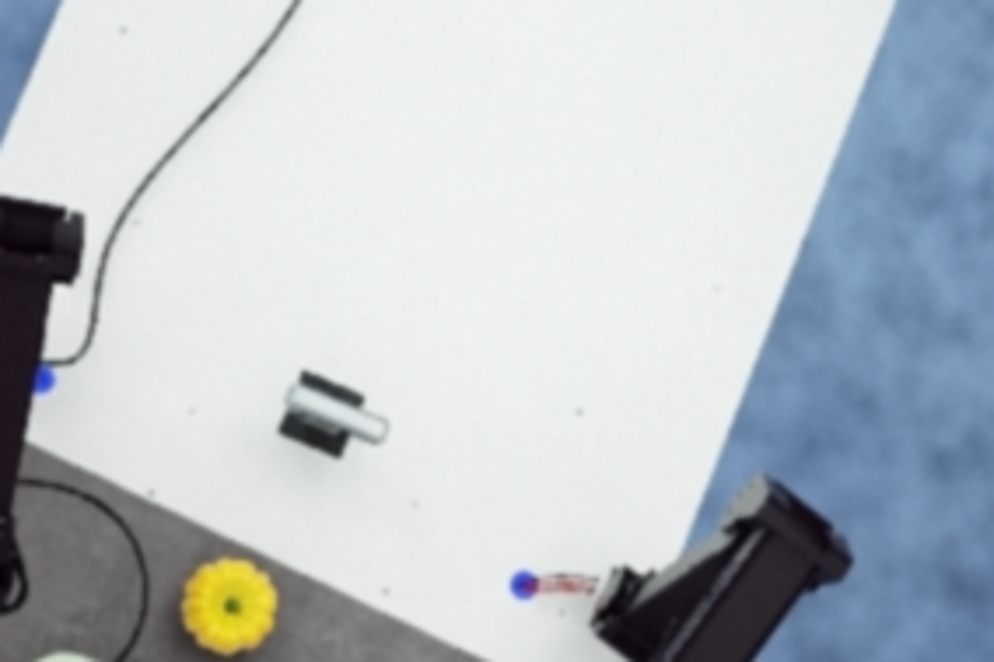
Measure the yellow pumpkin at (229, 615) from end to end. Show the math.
Actual span ~ 8.0 cm
Edge pixels: (229, 560), (229, 654)
Span in the image = 654 - 560 = 94 px
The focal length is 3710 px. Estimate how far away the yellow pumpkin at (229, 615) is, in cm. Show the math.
Depth = focal length * actual span / span in the image = 3710 * 8.0 / 94 = 315.7 cm
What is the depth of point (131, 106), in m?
3.194
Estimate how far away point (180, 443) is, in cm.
318.1
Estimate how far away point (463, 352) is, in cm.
323.6
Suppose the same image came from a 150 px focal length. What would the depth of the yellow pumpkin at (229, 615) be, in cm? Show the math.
Depth = focal length * actual span / span in the image = 150 * 8.0 / 94 = 12.8 cm
